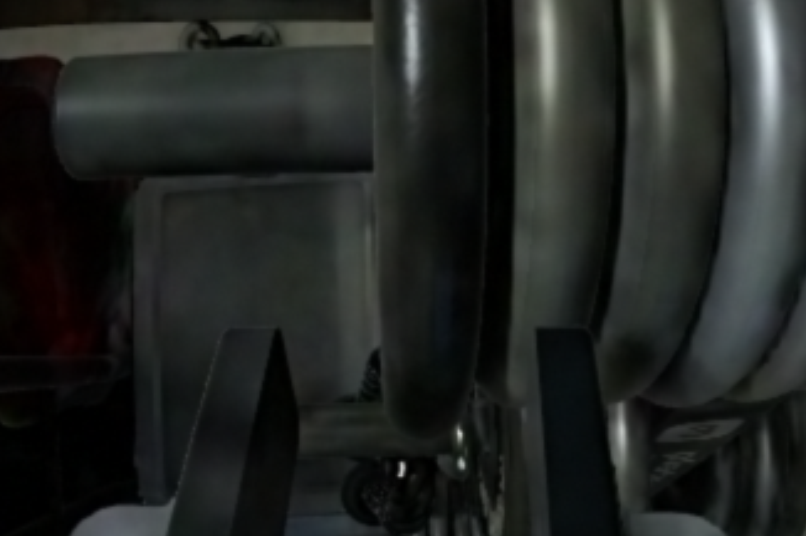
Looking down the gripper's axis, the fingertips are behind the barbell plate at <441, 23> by 0.7 inches.
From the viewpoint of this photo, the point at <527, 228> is 4.4 inches away.
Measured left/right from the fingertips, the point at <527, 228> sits 0.6 inches to the right.
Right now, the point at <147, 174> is 3.0 inches from the gripper tips.
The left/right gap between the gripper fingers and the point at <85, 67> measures 2.6 inches to the left.
